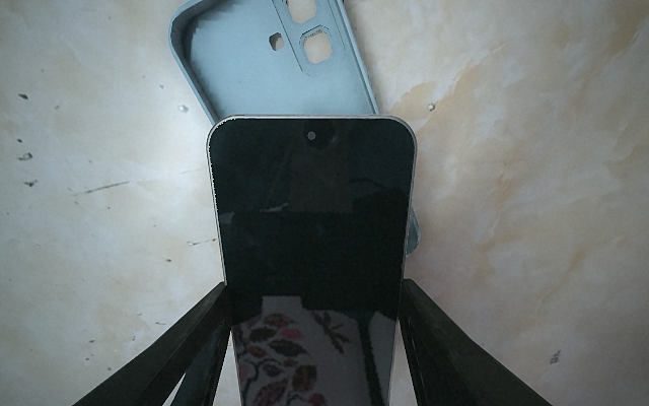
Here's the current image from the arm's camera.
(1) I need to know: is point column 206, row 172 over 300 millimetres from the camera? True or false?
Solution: false
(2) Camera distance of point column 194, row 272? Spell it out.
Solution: one hundred forty-nine millimetres
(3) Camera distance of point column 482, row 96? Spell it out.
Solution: one hundred twenty millimetres
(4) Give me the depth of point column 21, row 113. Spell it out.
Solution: one hundred twenty millimetres
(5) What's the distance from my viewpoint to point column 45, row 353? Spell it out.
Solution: one hundred sixty-seven millimetres
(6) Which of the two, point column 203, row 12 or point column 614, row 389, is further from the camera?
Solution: point column 614, row 389
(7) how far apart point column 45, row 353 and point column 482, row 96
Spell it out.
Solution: three hundred twenty millimetres
